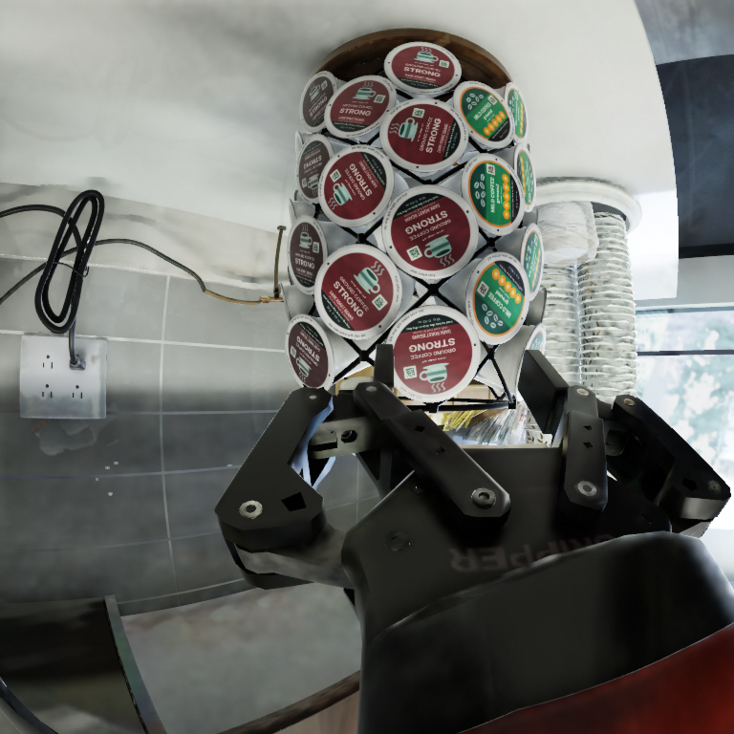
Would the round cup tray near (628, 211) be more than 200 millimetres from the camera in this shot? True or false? True.
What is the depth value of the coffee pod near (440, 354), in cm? 18.0 centimetres.
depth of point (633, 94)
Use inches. 7.8 inches.
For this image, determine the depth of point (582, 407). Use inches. 4.2 inches.
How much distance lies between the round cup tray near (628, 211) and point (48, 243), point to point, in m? 0.783 metres.
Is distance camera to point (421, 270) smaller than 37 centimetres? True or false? True.
